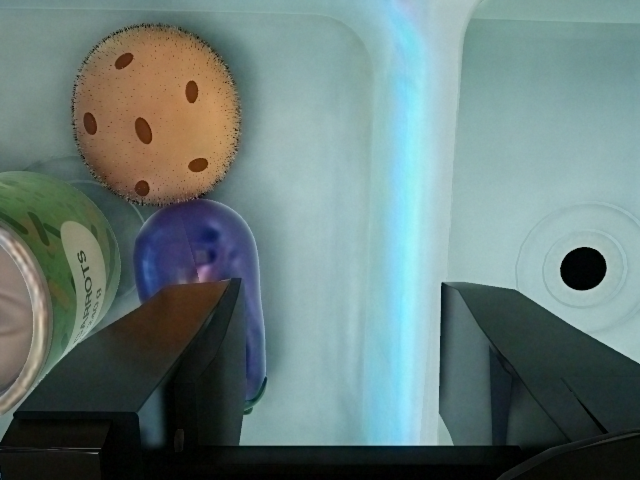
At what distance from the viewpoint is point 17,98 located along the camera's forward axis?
19.0cm

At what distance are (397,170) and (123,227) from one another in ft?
0.335

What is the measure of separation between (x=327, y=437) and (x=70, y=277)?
112 mm

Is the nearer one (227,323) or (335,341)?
(227,323)

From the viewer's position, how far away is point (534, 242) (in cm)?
20.0

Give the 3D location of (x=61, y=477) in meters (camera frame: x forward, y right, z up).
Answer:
(0.053, -0.024, -0.022)

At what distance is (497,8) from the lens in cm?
16.4

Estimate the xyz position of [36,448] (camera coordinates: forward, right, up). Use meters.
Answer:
(0.052, -0.026, -0.019)

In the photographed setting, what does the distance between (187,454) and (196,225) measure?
0.351ft

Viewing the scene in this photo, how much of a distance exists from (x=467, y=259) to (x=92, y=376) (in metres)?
0.157

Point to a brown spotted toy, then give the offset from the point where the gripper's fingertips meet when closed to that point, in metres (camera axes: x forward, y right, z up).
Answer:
(181,117), offset (0.060, -0.044, 0.053)

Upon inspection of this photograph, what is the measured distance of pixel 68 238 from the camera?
0.163 meters

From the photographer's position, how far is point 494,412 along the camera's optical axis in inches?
2.92

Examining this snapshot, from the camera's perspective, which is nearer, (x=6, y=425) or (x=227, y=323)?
(x=227, y=323)

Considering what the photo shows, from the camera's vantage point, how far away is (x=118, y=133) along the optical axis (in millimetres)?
165

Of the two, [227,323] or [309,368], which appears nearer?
[227,323]

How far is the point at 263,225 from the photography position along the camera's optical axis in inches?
7.89

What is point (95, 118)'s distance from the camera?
16.6 cm
